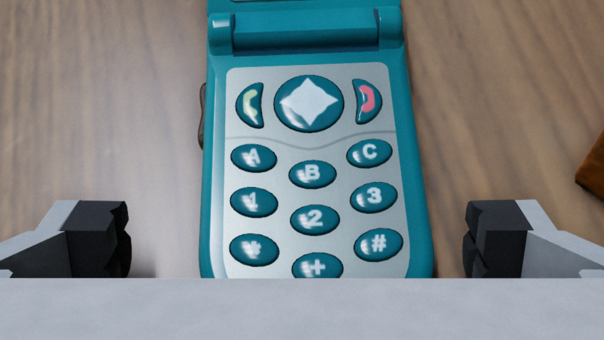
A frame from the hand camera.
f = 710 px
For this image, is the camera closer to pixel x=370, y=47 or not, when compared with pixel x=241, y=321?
No
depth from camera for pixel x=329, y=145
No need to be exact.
In camera coordinates, pixel x=329, y=145 has a depth of 17cm.
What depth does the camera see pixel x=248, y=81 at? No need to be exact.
By my estimate, pixel x=248, y=81 is 18cm from the camera.
